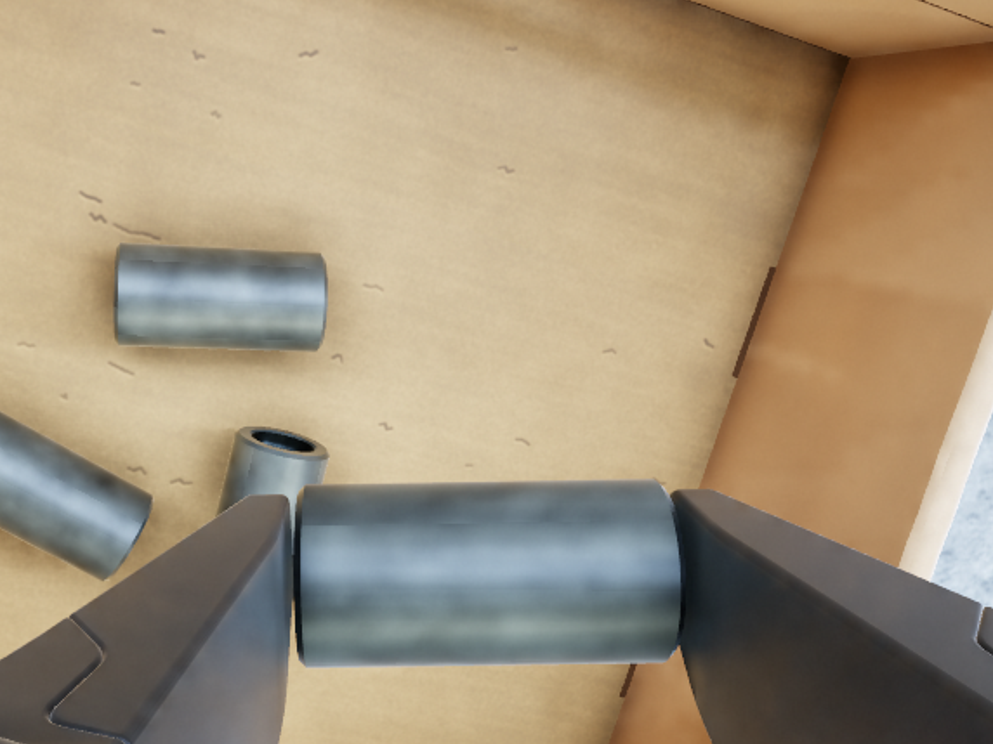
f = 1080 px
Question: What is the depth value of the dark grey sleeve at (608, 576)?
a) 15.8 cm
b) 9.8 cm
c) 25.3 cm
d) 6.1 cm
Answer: b

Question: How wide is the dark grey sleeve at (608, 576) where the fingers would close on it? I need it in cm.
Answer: 1.7 cm.

